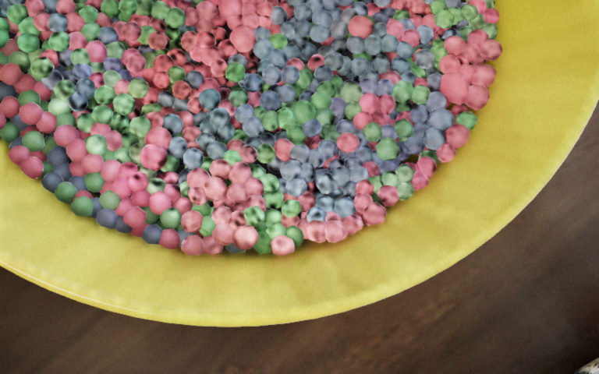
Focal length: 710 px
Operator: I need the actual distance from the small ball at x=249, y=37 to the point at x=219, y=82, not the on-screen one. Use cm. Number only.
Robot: 1.4
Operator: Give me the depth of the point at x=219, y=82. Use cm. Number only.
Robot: 18.1
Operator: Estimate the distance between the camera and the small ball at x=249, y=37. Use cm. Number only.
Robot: 18.1
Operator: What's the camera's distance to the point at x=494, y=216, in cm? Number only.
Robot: 14.4
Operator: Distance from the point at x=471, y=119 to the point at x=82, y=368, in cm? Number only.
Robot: 12.4
